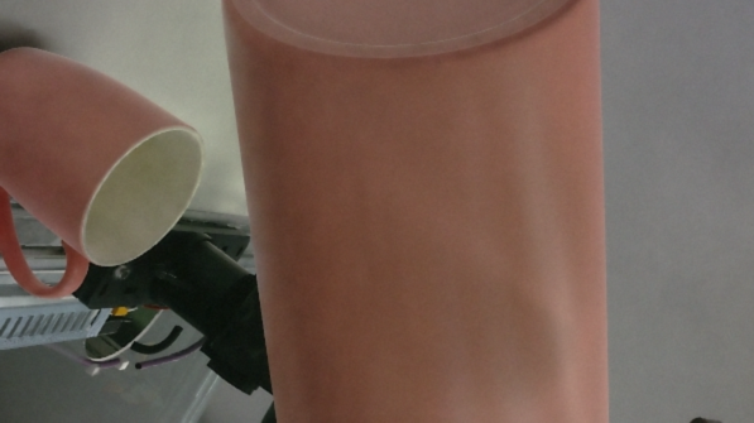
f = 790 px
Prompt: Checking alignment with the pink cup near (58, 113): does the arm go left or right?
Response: Hmm, left.

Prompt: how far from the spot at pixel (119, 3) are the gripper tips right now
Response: The fingertips are 15.3 in from the spot at pixel (119, 3).

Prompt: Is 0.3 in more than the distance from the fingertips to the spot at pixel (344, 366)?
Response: No.

